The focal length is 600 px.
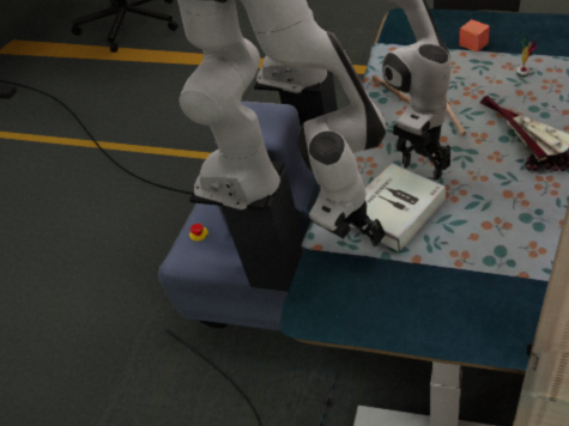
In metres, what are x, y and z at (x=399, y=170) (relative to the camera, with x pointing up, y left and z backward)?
(0.109, -0.296, -1.503)

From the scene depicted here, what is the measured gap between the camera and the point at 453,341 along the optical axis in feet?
3.95

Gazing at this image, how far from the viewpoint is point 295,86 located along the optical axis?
1.89 meters

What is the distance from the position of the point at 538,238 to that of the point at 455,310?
0.938 ft

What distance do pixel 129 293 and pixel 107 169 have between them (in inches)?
30.66

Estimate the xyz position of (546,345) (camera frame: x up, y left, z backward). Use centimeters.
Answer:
(-23.0, -45.1, -97.4)

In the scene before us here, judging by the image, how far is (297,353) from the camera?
2108mm

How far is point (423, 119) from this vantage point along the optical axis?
53.09 inches

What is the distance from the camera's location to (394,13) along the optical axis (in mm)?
2128

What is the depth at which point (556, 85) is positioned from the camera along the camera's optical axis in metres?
1.70

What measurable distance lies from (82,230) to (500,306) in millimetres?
1973

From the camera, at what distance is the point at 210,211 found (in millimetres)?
2181

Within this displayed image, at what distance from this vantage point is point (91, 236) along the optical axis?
8.807ft

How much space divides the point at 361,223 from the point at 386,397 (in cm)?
86.6

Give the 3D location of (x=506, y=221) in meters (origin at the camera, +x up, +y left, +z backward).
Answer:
(-0.022, -0.538, -1.386)

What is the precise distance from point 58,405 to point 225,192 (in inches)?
42.09

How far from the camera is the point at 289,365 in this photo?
208.4 cm
